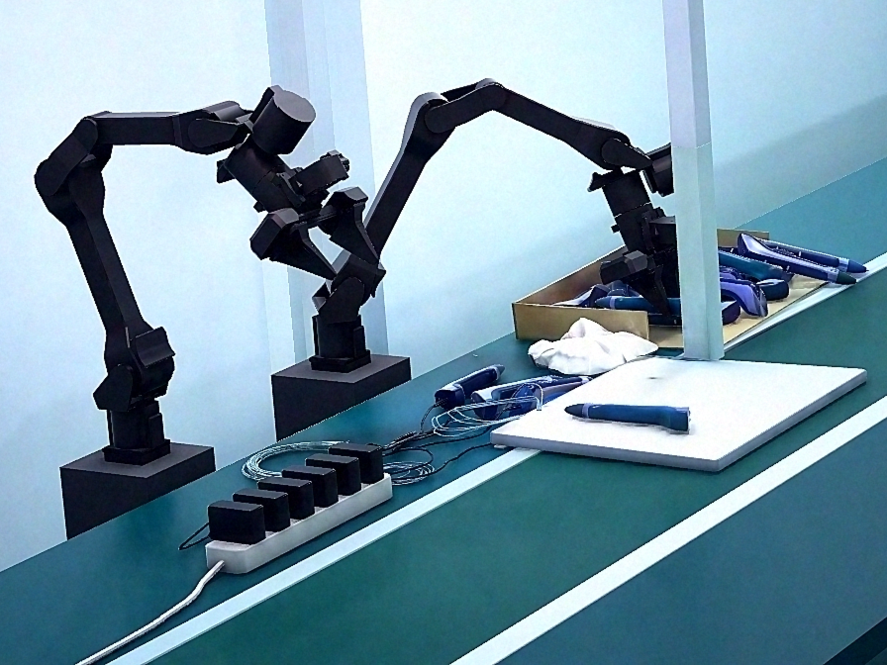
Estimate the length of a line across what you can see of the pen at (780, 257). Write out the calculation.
True size ≈ 18.3 cm
Edge pixels: (737, 242), (855, 283)
Size in pixels = sqrt((855 - 737)^2 + (283 - 242)^2) = 125 px
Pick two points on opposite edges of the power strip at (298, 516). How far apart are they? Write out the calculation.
True size ≈ 8.0 cm
Edge pixels: (279, 477), (310, 539)
Size in pixels = sqrt((310 - 279)^2 + (539 - 477)^2) = 69 px
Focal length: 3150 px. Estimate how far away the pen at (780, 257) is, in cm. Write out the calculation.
Distance = focal length * true size / size in pixels = 3150 * 18.3 / 125 = 461.2 cm
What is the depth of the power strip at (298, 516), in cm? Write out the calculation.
Distance = focal length * true size / size in pixels = 3150 * 8.0 / 69 = 365.2 cm
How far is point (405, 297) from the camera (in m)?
6.281
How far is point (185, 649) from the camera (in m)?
3.293
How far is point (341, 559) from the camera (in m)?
3.551
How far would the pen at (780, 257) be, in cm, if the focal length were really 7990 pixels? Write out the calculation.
Distance = focal length * true size / size in pixels = 7990 * 18.3 / 125 = 1169.7 cm
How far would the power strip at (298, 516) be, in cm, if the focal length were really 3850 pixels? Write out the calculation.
Distance = focal length * true size / size in pixels = 3850 * 8.0 / 69 = 446.4 cm
